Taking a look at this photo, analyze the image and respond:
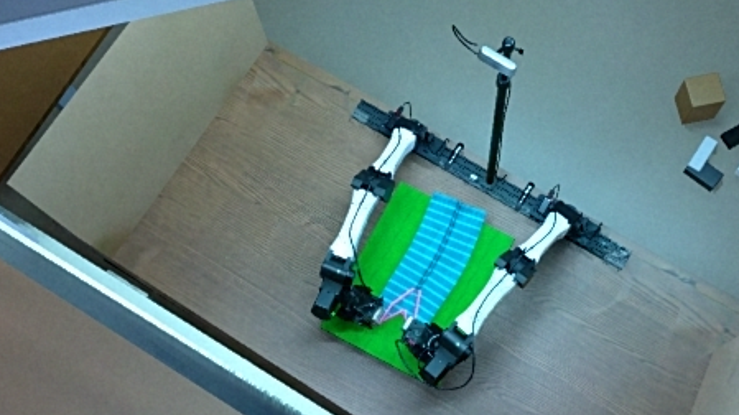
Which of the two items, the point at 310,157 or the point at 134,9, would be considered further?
the point at 310,157

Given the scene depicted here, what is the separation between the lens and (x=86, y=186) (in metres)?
2.75

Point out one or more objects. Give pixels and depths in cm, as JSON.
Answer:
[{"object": "striped garment", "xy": [463, 224], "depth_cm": 302.1}, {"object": "board", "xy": [392, 247], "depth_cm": 302.6}]

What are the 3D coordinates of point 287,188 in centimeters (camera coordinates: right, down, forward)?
(-23.9, -5.5, 317.0)

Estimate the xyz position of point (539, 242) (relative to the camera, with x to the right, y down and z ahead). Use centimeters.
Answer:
(44.1, 9.2, 281.6)

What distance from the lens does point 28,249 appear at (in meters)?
1.78

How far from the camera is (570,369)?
2.98 meters

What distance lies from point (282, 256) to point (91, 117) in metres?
0.76

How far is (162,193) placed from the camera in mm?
3190

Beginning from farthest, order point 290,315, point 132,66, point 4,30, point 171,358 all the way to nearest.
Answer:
point 290,315
point 132,66
point 171,358
point 4,30

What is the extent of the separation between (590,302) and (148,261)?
1257 millimetres

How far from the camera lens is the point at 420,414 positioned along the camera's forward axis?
2970mm

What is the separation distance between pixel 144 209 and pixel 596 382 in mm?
1369

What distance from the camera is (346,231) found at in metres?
2.76

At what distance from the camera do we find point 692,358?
9.719ft

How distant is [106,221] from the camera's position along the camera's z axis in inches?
116.98

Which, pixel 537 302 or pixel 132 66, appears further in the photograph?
pixel 537 302

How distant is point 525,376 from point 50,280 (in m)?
1.58
